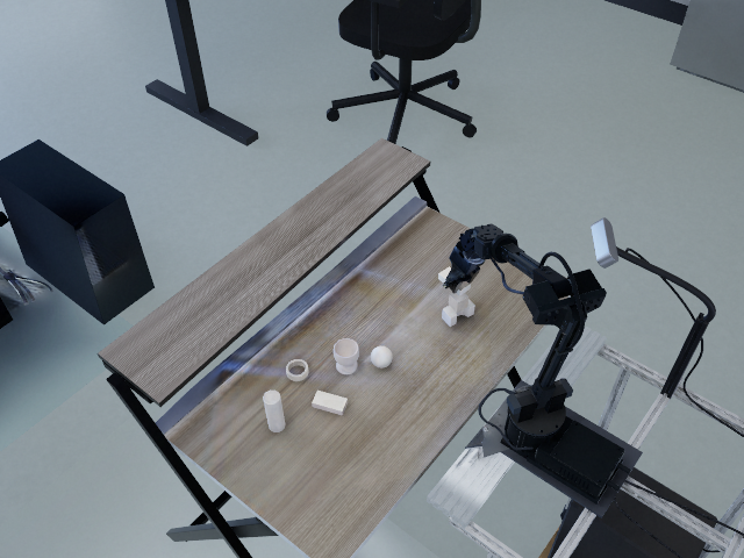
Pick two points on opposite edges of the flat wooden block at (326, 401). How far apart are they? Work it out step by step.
True span ≈ 6.3 cm
Edges: (313, 398), (346, 407)
Apparent span = sqrt((346 - 313)^2 + (407 - 398)^2) = 34 px
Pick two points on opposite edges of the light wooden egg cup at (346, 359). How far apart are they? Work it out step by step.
True span ≈ 6.9 cm
Edges: (346, 338), (346, 374)
Apparent span = 374 - 338 = 36 px
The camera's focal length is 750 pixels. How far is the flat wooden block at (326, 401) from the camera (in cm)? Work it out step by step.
Depth = focal length * true span / apparent span = 750 * 6.3 / 34 = 139.0 cm
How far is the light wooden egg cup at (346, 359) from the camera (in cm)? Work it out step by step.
Depth = focal length * true span / apparent span = 750 * 6.9 / 36 = 143.8 cm
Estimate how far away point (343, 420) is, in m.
1.37
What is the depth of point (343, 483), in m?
1.28
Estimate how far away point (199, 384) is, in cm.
142.0
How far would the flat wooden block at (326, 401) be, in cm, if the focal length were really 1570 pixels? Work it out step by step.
Depth = focal length * true span / apparent span = 1570 * 6.3 / 34 = 290.9 cm
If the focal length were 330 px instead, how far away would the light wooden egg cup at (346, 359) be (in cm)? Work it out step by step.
Depth = focal length * true span / apparent span = 330 * 6.9 / 36 = 63.2 cm
